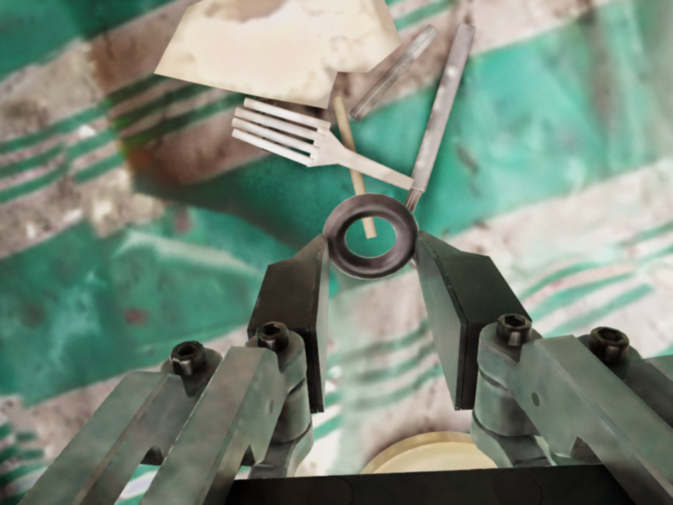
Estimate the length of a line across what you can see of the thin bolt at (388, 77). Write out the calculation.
True size ~ 5.9 cm
Edge pixels: (352, 118), (434, 27)
Size in pixels = sqrt((434 - 352)**2 + (118 - 27)**2) = 122 px
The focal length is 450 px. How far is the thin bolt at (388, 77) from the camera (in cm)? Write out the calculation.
Depth = focal length * true size / size in pixels = 450 * 5.9 / 122 = 21.8 cm
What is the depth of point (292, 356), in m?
0.07
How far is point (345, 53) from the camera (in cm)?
22.2
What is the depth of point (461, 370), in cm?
8.4
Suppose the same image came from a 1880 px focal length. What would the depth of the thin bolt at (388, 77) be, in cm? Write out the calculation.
Depth = focal length * true size / size in pixels = 1880 * 5.9 / 122 = 90.9 cm
